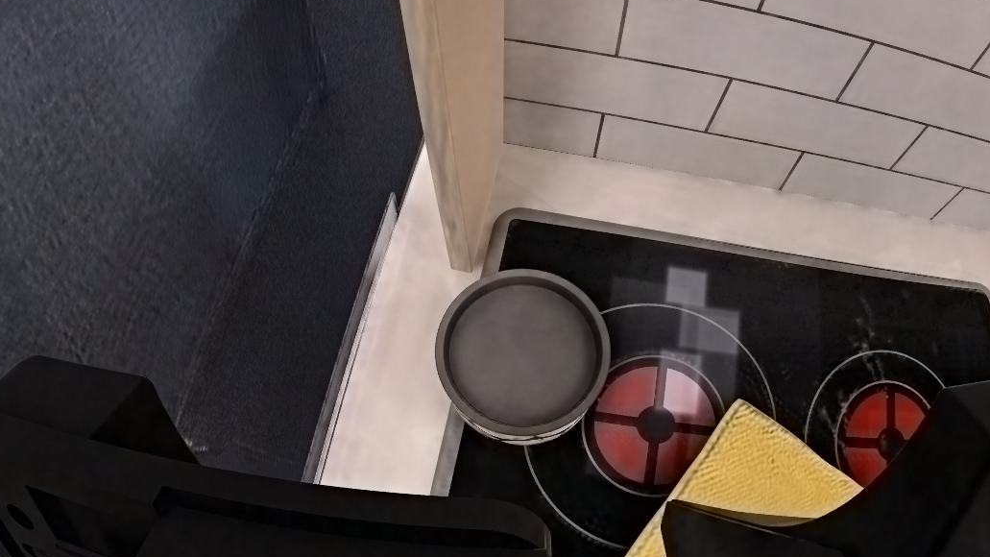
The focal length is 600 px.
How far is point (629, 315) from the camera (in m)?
0.257
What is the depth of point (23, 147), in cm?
20.8
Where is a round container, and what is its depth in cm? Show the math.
Pixel: (489, 362)
Opposite edges: (460, 292), (583, 415)
Size in pixels = sqrt((583 - 460)^2 + (415 - 292)^2) = 174 px
Physical size ≈ 6.5 cm
Depth = focal length * physical size / size in pixels = 600 * 6.5 / 174 = 22.4 cm
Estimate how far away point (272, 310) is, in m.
0.558
